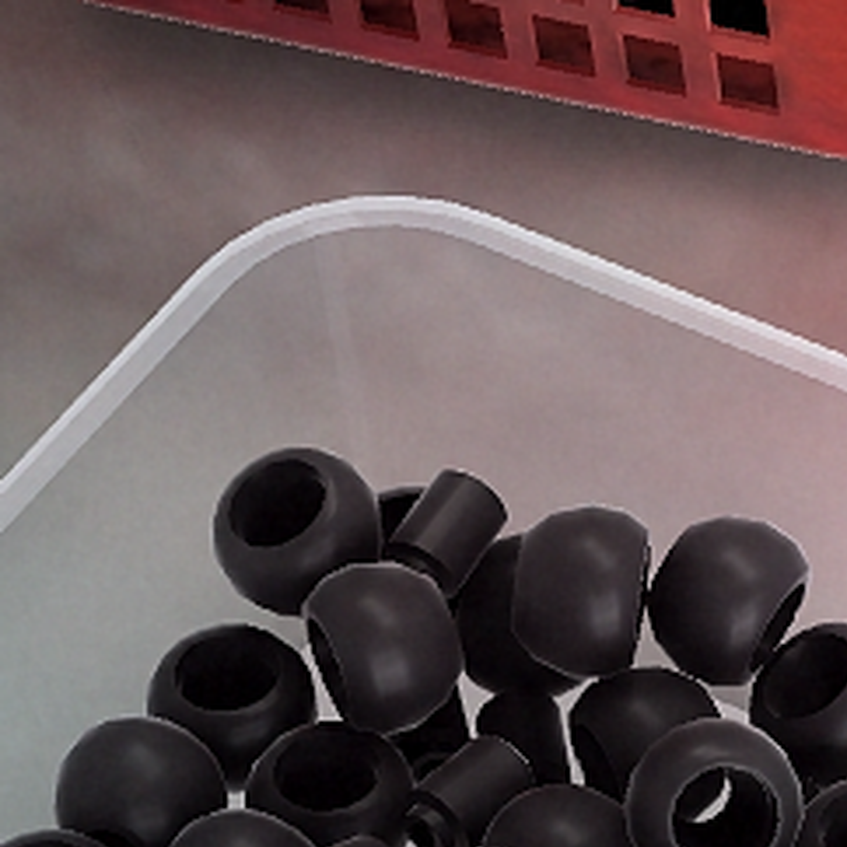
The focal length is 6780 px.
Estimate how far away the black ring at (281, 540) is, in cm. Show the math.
Actual size ≈ 1.7 cm
Edges: (228, 577), (360, 476)
Apparent size = √((360 − 228)² + (577 − 476)²) = 166 px
Distance = focal length × actual size ÷ apparent size = 6780 × 1.7 ÷ 166 = 69.4 cm
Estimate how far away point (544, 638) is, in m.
0.69
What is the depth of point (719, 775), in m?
0.69
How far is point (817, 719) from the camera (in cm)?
69.2
